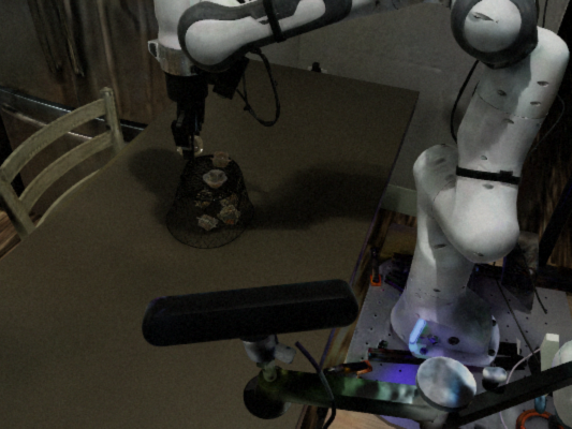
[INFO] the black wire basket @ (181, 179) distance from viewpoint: 110.2 centimeters
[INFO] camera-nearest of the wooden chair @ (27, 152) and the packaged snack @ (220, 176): The packaged snack
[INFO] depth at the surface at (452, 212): 88.7 centimeters
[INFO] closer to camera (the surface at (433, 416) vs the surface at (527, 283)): The surface at (433, 416)
